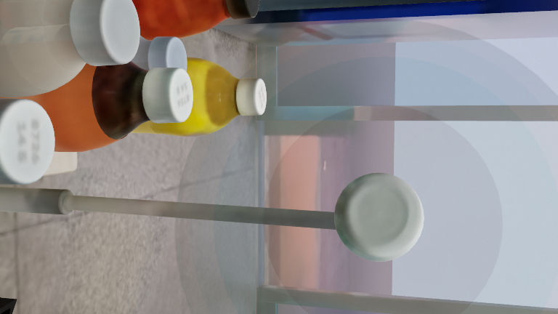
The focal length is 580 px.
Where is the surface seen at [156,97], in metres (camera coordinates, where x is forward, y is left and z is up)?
(0.309, 0.065, 0.031)

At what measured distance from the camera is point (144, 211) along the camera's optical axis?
753 mm

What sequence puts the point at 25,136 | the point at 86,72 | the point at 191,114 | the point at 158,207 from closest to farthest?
1. the point at 25,136
2. the point at 86,72
3. the point at 191,114
4. the point at 158,207

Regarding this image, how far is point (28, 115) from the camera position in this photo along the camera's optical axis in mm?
203

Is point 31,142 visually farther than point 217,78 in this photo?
No

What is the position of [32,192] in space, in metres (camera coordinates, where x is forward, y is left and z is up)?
(0.802, 0.341, -0.050)

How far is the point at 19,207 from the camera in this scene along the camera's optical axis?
80.5cm

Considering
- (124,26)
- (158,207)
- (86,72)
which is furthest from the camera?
(158,207)

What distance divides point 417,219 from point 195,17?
0.297 metres

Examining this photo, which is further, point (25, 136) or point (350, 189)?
point (350, 189)

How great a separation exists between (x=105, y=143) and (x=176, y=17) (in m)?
0.153

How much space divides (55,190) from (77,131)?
528 mm

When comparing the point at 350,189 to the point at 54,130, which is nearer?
the point at 54,130

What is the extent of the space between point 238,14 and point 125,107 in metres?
0.166

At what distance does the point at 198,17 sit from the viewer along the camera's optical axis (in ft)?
1.468

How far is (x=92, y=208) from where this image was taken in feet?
2.556

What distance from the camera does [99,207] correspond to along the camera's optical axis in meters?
0.774

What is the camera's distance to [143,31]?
46.0 cm

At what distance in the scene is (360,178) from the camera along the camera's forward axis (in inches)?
23.74

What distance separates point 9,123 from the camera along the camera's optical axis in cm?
19.4

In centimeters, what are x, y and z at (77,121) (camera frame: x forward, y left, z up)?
(31.1, 10.8, 1.9)

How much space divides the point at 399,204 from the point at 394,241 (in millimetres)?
38

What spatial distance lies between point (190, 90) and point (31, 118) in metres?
0.134
